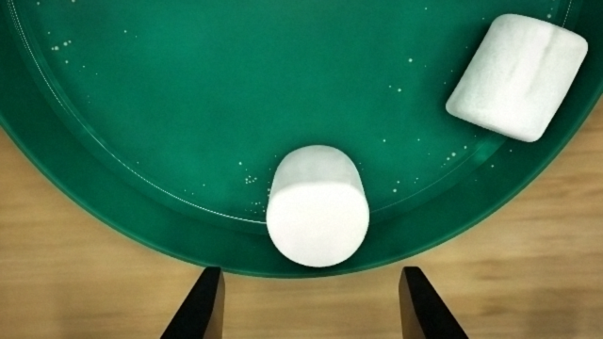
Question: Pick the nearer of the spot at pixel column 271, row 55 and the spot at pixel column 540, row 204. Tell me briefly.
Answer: the spot at pixel column 271, row 55

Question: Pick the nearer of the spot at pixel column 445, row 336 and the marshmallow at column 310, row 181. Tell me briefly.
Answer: the spot at pixel column 445, row 336

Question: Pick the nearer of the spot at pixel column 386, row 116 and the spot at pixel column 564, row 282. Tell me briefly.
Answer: the spot at pixel column 386, row 116

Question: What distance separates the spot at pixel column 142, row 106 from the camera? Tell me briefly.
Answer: Roughly 153mm from the viewpoint.

